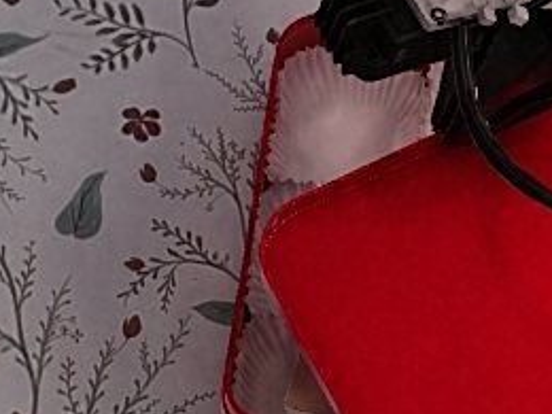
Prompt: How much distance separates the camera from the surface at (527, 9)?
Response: 86.8 centimeters

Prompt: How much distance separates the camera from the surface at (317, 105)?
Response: 109.8 centimeters

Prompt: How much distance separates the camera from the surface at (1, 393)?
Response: 104.3 centimeters

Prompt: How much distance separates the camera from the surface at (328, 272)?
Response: 96.3 centimeters

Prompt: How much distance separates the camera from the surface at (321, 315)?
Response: 95.5 centimeters

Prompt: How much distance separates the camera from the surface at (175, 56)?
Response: 111.5 centimeters

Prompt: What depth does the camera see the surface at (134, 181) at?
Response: 108.7 centimeters

